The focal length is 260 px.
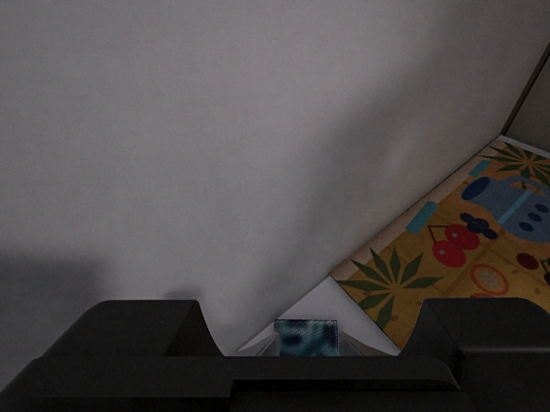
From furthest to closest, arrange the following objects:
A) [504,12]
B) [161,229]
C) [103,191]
[504,12], [161,229], [103,191]

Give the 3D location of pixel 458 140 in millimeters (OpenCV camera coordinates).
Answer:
(186, -68, 241)

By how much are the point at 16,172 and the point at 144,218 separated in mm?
34

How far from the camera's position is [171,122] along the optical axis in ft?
0.261

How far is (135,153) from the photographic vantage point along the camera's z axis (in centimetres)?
8.0

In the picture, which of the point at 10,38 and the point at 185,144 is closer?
the point at 10,38

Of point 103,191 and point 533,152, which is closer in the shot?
point 103,191

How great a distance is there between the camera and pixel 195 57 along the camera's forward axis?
0.072m

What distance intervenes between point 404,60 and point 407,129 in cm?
5.5

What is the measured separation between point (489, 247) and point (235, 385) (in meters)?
0.270

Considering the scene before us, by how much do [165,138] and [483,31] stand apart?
209mm

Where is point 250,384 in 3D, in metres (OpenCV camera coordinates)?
(-0.003, 0.022, 0.037)

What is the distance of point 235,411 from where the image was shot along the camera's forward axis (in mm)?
35

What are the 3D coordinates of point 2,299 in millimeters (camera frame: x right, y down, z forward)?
(-75, 24, 86)

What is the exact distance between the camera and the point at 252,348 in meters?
0.111

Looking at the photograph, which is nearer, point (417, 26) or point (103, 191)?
point (103, 191)

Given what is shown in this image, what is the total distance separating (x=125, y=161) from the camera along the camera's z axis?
80 millimetres

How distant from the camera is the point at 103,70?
0.208ft

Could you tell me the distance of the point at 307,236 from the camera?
0.169 metres

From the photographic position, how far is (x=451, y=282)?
0.676 feet

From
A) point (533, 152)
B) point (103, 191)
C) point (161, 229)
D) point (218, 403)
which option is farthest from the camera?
point (533, 152)

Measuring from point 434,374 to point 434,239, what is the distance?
237 mm

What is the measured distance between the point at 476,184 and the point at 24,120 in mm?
350
